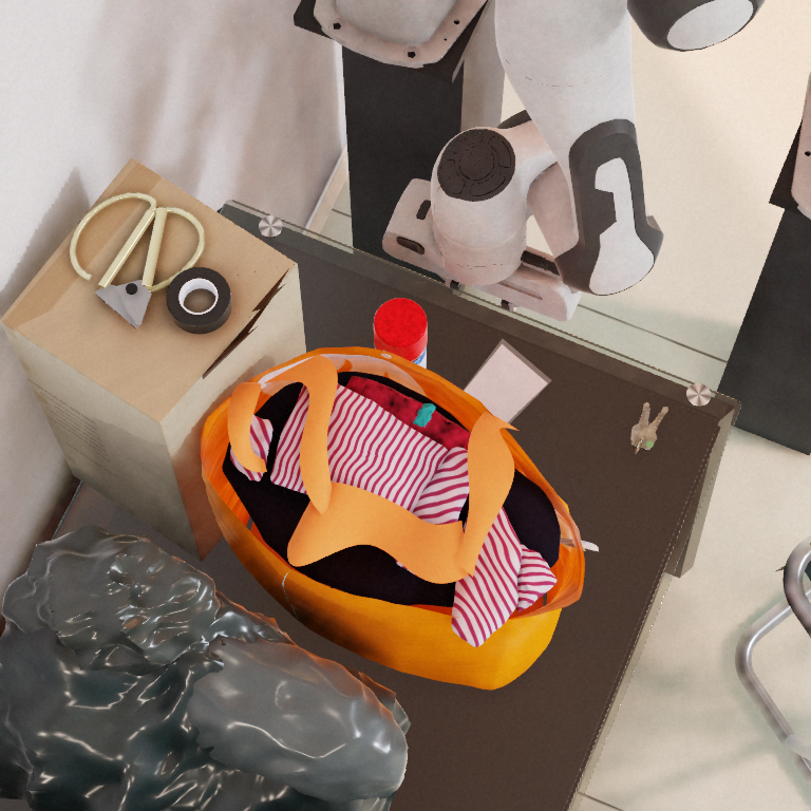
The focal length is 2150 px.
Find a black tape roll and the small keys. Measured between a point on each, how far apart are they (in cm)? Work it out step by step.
Black tape roll: at (192, 323), depth ≈ 176.3 cm
Small keys: at (640, 432), depth ≈ 218.8 cm
Difference across the image ≈ 42.3 cm
Depth difference = 218.8 - 176.3 = 42.5 cm
Total distance = √(difference across the image² + depth difference²) = √(42.3² + 42.5²) = 60.0 cm
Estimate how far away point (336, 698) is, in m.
1.76
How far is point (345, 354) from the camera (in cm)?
188.3
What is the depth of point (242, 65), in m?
2.24
